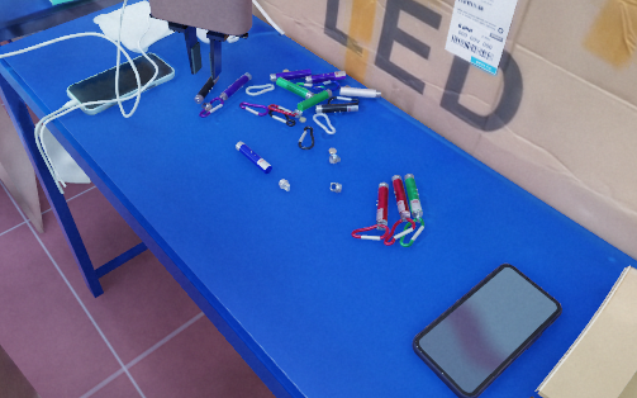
| viewer distance to the phone seen at 521,304 (inches) | 22.7 |
| viewer distance to the red laser pointer seen at 383,214 (inches) | 25.0 |
| viewer distance to the spot at 438,110 (inches) | 29.1 |
| viewer distance to the spot at 574,85 (inches) | 22.8 |
| viewer distance to the spot at 552,383 (inches) | 18.3 |
